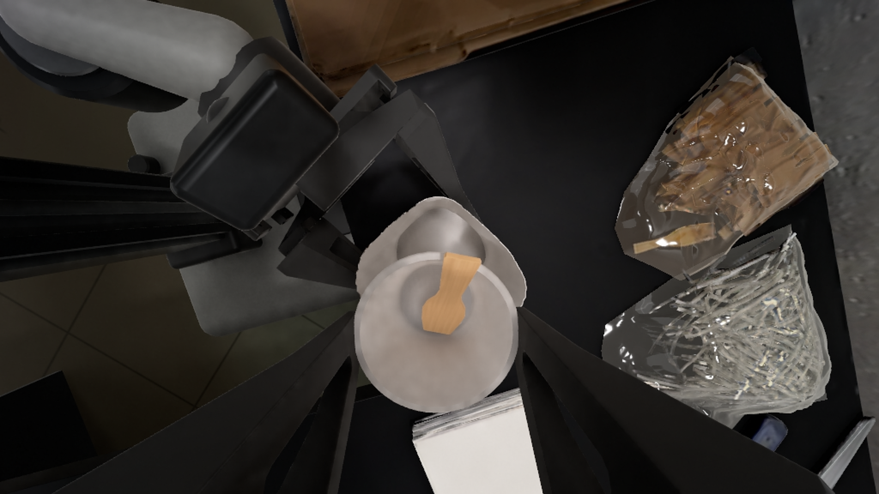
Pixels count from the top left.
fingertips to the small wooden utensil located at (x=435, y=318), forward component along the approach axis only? 17 millimetres.
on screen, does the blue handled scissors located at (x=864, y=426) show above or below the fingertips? Below.
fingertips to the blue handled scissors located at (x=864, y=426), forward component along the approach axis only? 73 millimetres.
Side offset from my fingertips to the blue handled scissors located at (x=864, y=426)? Right by 339 millimetres.
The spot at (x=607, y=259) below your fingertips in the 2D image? No.
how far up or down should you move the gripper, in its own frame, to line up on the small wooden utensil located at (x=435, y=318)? Down by 13 millimetres.
